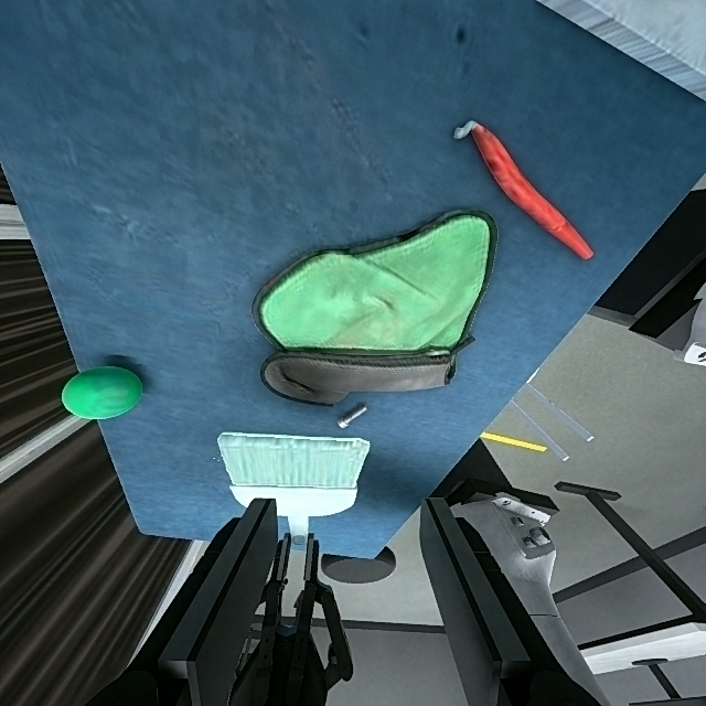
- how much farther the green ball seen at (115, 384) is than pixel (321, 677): 55 millimetres.
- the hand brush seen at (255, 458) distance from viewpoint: 174 millimetres.
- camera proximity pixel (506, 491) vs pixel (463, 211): Pixel (463, 211).
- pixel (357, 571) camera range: 782 millimetres.
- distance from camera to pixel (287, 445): 168 millimetres.
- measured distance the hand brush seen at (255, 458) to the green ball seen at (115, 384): 213 millimetres.
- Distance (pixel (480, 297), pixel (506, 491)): 415 millimetres.
